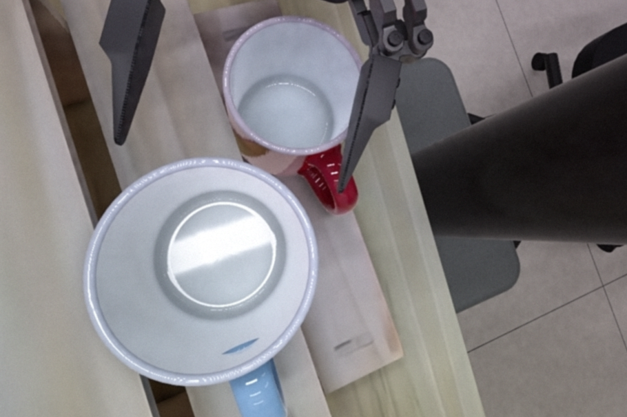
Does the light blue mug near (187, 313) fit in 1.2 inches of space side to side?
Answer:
no
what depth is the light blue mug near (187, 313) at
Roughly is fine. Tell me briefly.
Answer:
The light blue mug near (187, 313) has a depth from the camera of 9 inches.
